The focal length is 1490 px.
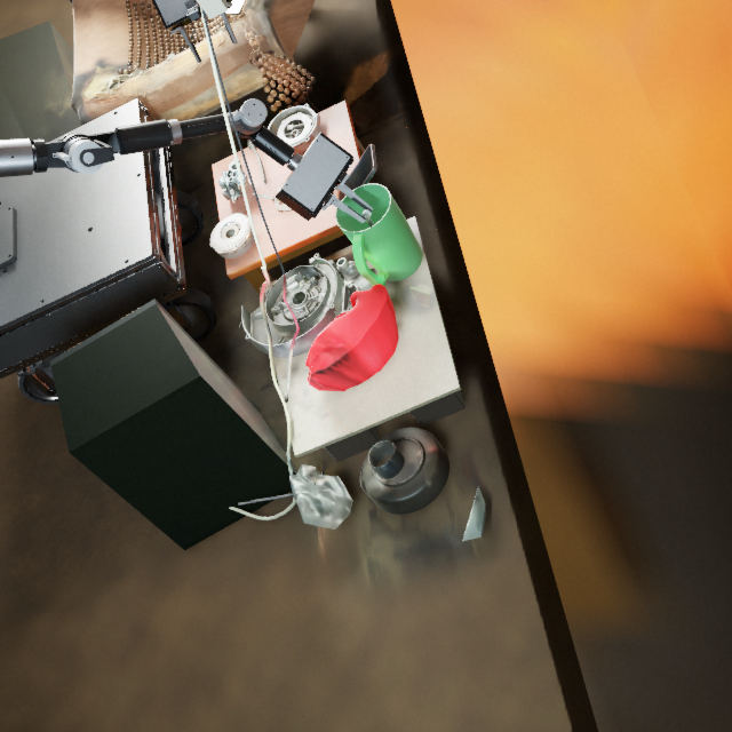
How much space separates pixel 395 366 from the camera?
2.97 meters

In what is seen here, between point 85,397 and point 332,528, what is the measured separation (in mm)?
538

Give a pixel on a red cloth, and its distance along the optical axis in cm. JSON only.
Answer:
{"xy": [349, 342], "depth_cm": 290.1}

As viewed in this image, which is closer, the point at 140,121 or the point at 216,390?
the point at 216,390

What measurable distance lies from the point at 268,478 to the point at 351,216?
22.07 inches

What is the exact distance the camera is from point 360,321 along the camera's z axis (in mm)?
2909

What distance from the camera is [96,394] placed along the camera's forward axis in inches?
111.76

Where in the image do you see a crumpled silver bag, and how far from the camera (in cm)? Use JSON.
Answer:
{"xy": [323, 508], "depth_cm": 291.4}

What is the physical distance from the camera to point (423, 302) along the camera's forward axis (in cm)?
303.0

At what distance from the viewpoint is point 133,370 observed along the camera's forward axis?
2830mm

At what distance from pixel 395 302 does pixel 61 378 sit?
0.69 m

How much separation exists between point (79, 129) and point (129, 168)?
24.0 cm

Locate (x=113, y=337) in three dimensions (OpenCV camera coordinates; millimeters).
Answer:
(-492, -55, 2904)

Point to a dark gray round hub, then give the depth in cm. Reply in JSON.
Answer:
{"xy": [387, 479], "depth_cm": 289.8}

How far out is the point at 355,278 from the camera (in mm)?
3124

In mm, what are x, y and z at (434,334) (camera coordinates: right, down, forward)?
(136, -63, 2972)

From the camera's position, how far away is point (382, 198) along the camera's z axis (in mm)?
3034

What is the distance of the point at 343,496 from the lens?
114.97 inches

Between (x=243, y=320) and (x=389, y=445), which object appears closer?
(x=389, y=445)

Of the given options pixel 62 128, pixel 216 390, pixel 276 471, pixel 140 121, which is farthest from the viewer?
pixel 62 128
